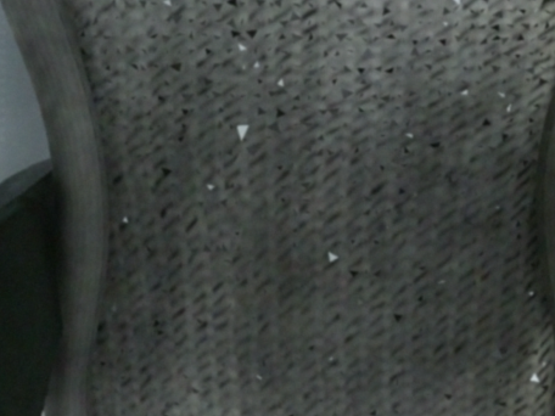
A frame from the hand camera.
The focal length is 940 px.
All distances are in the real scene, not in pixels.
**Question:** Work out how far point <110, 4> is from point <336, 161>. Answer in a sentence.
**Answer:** Taking depth into account, point <110, 4> and point <336, 161> are 3.8 cm apart.

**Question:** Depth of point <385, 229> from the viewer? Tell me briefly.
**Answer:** The camera's distance to point <385, 229> comes out to 14.1 cm.

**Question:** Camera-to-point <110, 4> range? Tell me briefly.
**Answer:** The depth of point <110, 4> is 12.7 cm.

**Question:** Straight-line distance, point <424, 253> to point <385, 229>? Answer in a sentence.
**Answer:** The segment joining point <424, 253> and point <385, 229> has a length of 0.7 cm.

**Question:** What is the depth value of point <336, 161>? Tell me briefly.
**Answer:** Point <336, 161> is at a depth of 13.6 cm.

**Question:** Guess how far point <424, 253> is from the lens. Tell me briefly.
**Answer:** The depth of point <424, 253> is 14.3 cm.

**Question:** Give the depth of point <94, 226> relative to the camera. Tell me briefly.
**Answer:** Along the camera's viewing axis, point <94, 226> is 13.9 cm out.

